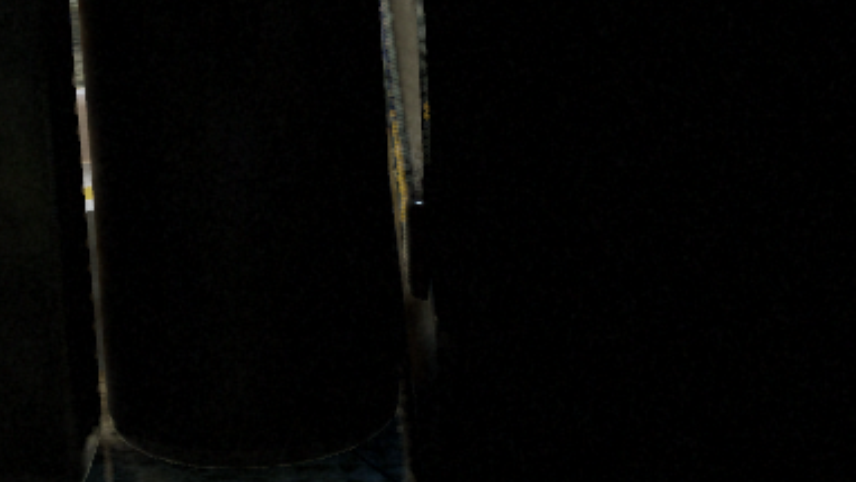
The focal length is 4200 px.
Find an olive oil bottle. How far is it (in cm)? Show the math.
Position in the image: (231, 323)
Opposite edges: (83, 79), (383, 63)
Apparent size = √((383 - 83)² + (79 - 63)²) = 300 px
Actual size ≈ 8.8 cm
Depth = focal length · actual size / apparent size = 4200 · 8.8 / 300 = 123.2 cm
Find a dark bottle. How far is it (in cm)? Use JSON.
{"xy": [32, 368], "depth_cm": 121.7}
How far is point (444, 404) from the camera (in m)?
1.23
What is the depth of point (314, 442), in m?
1.24
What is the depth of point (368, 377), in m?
1.25
